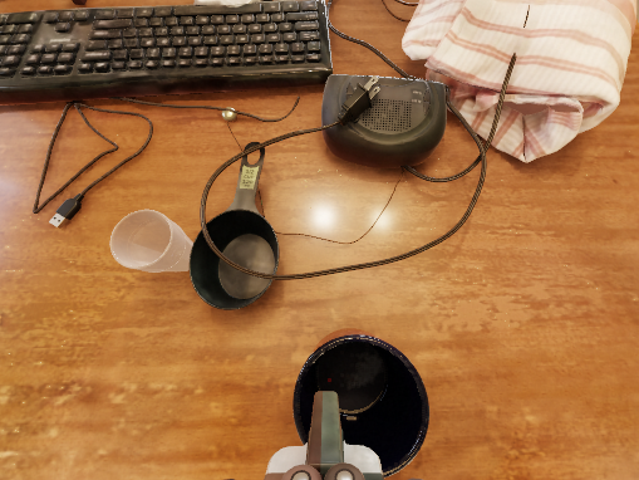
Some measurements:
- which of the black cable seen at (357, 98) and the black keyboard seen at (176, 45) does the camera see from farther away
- the black keyboard
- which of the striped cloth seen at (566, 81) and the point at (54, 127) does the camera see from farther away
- the point at (54, 127)
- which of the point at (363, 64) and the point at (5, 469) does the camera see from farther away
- the point at (363, 64)
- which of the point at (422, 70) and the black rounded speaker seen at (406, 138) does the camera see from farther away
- the point at (422, 70)
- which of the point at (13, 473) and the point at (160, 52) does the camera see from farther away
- the point at (160, 52)
